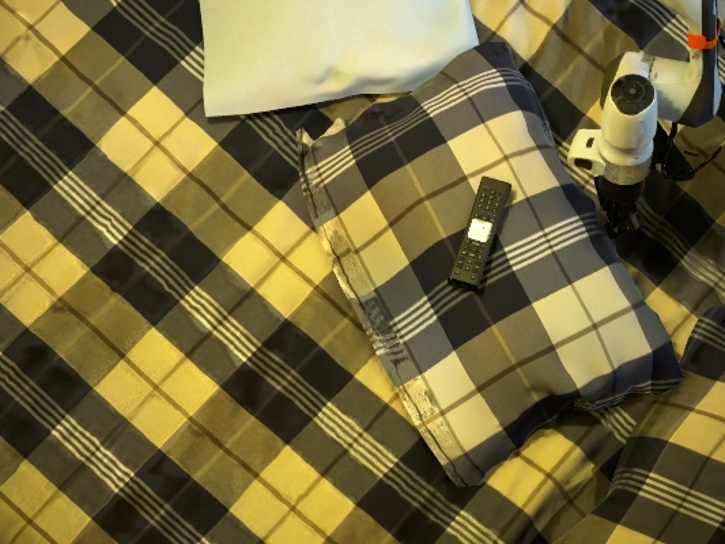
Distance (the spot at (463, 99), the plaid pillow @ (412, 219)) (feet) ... 0.8
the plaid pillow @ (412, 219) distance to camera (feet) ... 14.9
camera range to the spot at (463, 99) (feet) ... 15.2
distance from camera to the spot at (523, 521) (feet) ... 14.7
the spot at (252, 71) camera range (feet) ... 15.6
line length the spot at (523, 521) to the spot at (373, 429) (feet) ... 1.0
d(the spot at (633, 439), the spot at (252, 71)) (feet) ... 2.9
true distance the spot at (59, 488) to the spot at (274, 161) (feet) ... 2.2
